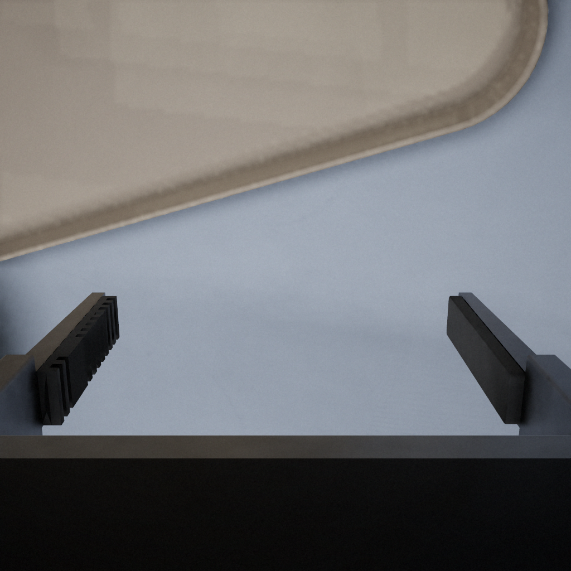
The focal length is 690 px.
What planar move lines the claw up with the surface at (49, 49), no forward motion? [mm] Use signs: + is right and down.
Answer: [-86, -74]
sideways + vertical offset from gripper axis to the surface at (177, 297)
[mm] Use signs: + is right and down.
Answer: [-47, 30]
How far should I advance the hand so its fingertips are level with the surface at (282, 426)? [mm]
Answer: 125
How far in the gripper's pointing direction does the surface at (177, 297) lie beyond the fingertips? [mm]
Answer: 112
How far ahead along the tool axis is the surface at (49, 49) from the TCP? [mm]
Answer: 86
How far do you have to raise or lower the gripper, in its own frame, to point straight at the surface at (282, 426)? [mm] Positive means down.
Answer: 101
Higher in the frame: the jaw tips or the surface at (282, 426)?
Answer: the jaw tips
